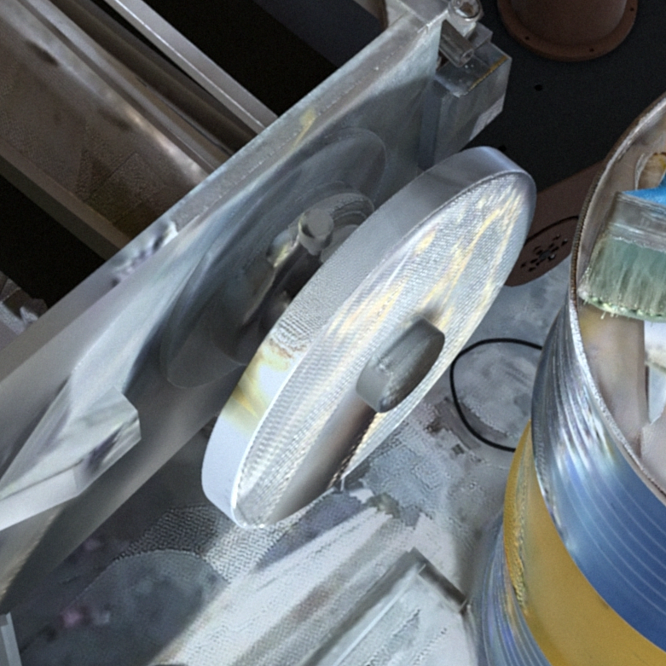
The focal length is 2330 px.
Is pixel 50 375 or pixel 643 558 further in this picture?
pixel 643 558

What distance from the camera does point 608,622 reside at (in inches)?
99.36

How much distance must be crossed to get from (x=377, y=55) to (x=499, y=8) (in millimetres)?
931

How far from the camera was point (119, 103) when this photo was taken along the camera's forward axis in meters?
2.36

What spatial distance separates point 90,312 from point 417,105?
0.50 metres

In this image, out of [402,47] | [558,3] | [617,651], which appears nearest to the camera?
[402,47]

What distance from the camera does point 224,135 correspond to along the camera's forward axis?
238.5 cm

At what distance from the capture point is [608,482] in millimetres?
2304

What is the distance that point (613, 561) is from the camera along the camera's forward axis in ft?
7.89

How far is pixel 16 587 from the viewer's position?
245.1 cm

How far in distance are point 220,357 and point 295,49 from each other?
0.35 m

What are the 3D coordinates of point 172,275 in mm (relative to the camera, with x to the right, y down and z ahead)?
(-152, -55, 2219)

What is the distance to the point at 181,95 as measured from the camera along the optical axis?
2417 mm

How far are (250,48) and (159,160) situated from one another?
304 millimetres

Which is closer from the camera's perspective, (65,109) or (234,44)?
(65,109)

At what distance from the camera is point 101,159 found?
235.4 centimetres

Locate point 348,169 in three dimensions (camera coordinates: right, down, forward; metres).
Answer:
(0.016, -0.167, 2.377)
